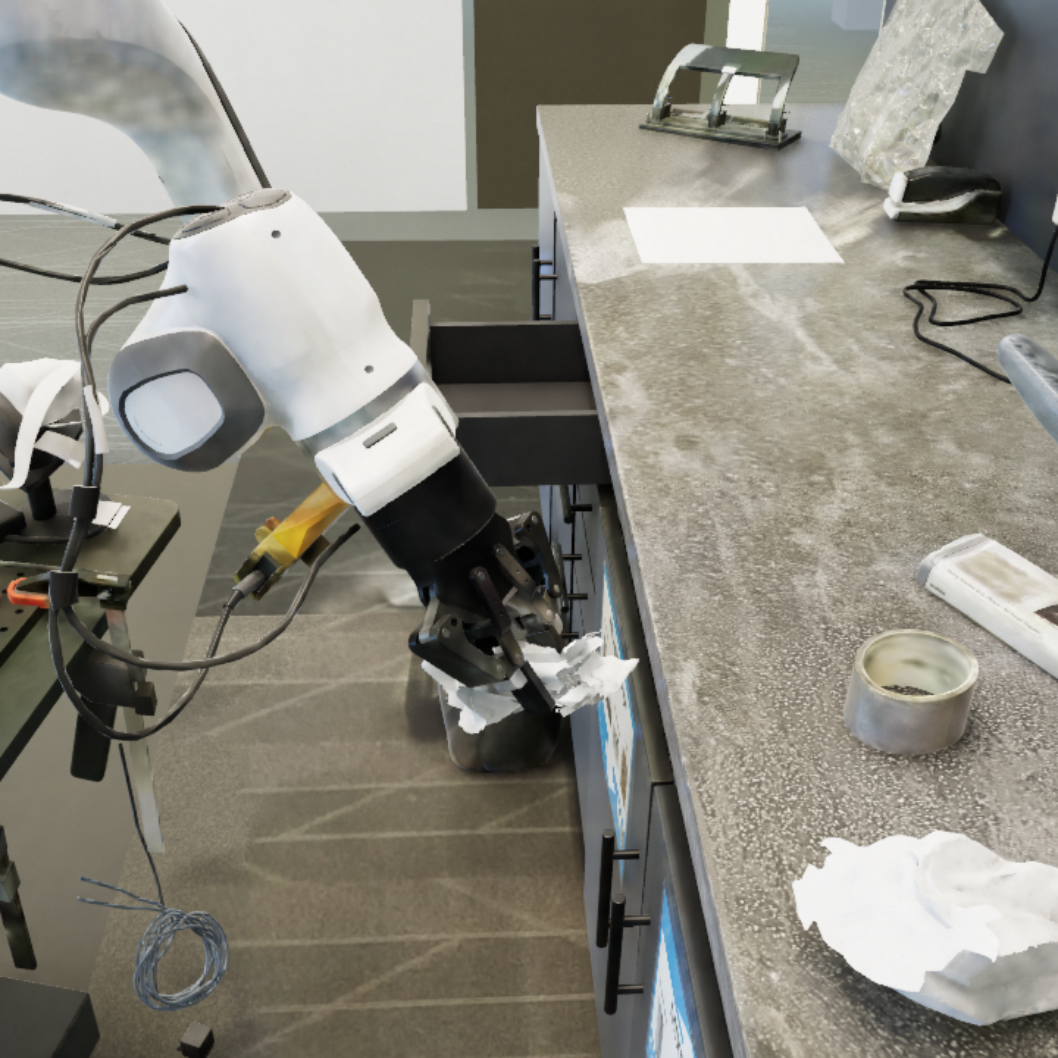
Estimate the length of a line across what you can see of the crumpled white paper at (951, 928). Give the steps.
Physical size ≈ 9.1 cm
Endpoints: (925, 1006), (981, 845)
Apparent size = sqrt((981 - 925)^2 + (1006 - 845)^2) = 170 px
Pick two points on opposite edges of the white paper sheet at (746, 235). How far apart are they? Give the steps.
Physical size ≈ 26.4 cm
Endpoints: (632, 235), (823, 235)
Apparent size = 823 - 632 = 191 px
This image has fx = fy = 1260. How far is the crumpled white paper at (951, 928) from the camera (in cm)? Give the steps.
Depth = focal length * physical size / apparent size = 1260 * 9.1 / 170 = 67.4 cm
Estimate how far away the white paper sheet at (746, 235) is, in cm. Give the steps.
Depth = focal length * physical size / apparent size = 1260 * 26.4 / 191 = 174.2 cm
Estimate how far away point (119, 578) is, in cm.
106.5
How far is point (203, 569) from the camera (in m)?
2.56
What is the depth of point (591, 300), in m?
1.54
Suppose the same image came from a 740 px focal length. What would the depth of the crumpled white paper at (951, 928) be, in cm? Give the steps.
Depth = focal length * physical size / apparent size = 740 * 9.1 / 170 = 39.6 cm
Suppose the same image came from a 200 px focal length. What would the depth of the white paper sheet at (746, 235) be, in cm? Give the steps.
Depth = focal length * physical size / apparent size = 200 * 26.4 / 191 = 27.6 cm
